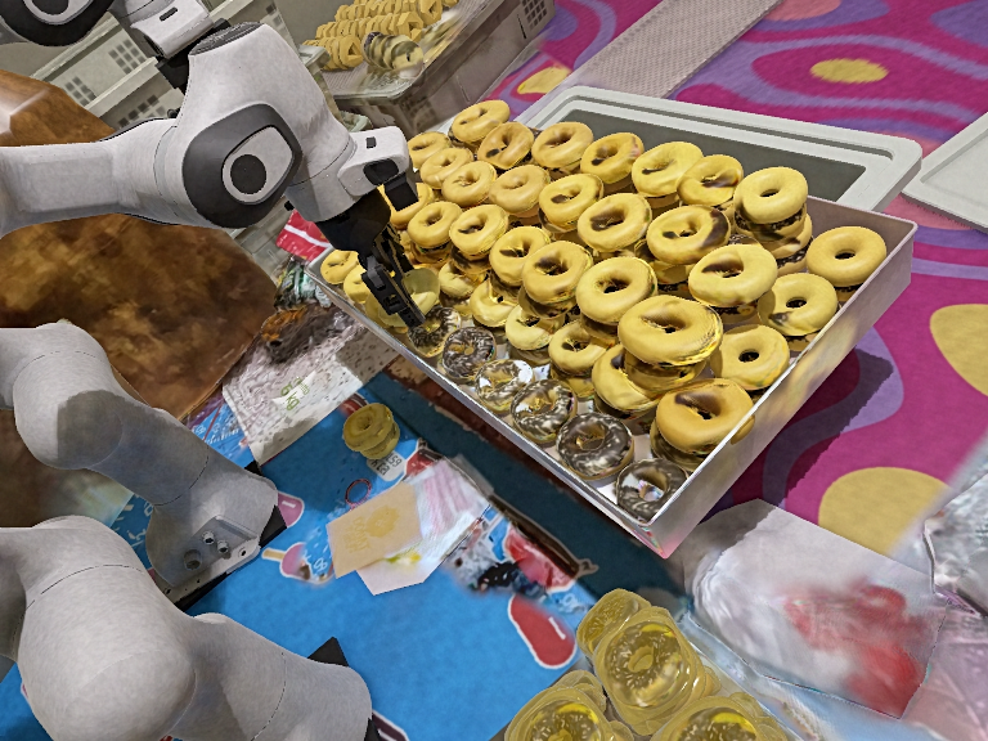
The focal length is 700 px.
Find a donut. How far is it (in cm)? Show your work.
Location: (578, 256)
Edges: (531, 297), (581, 247)
Size in pixels = √((581 - 531)² + (297 - 247)²) = 71 px
Actual size ≈ 7.8 cm
Distance from the camera = focal length · actual size / size in pixels = 700 · 7.8 / 71 = 76.9 cm
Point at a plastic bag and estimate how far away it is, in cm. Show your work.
Location: (820, 601)
Edges: (771, 677), (836, 535)
Size in pixels = √((836 - 771)² + (677 - 535)²) = 156 px
Actual size ≈ 15.8 cm
Distance from the camera = focal length · actual size / size in pixels = 700 · 15.8 / 156 = 70.9 cm
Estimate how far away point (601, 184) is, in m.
0.805
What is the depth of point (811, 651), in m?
0.644
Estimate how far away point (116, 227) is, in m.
1.186
